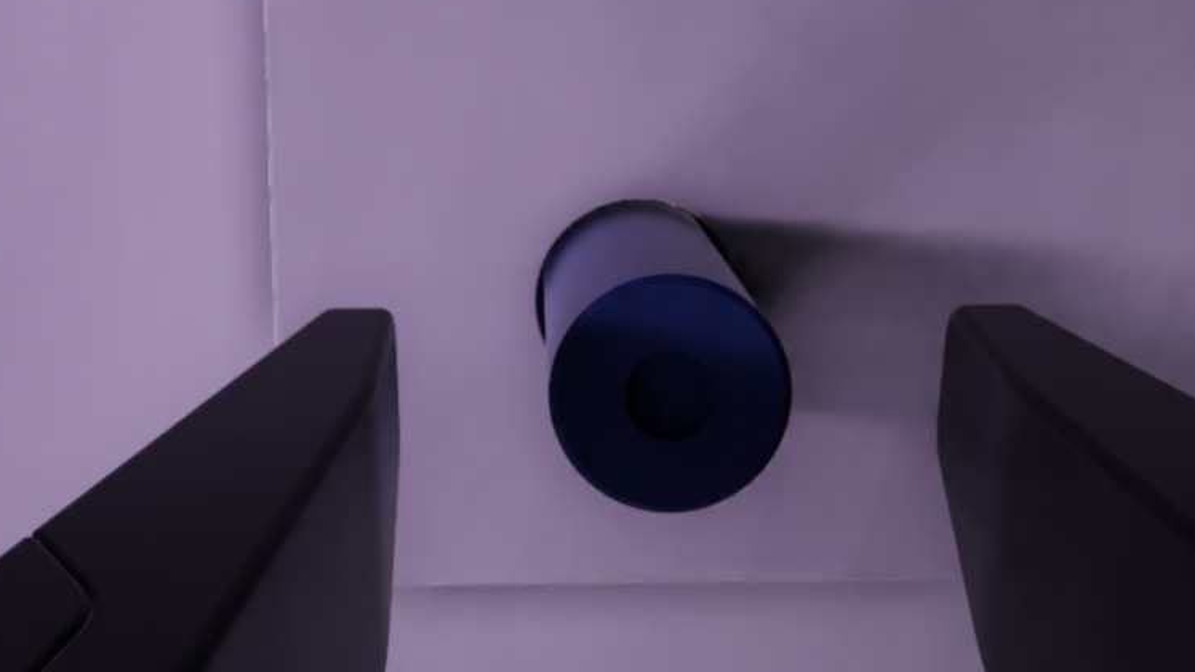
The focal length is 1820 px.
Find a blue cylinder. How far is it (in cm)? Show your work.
Location: (632, 365)
Edges: (554, 430), (747, 292)
Apparent span = √((747 - 554)² + (430 - 292)²) = 237 px
Actual span ≈ 1.5 cm
Distance = focal length · actual span / apparent span = 1820 · 1.5 / 237 = 11.5 cm
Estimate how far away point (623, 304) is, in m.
0.116
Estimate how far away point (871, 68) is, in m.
0.150
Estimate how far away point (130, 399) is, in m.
0.166
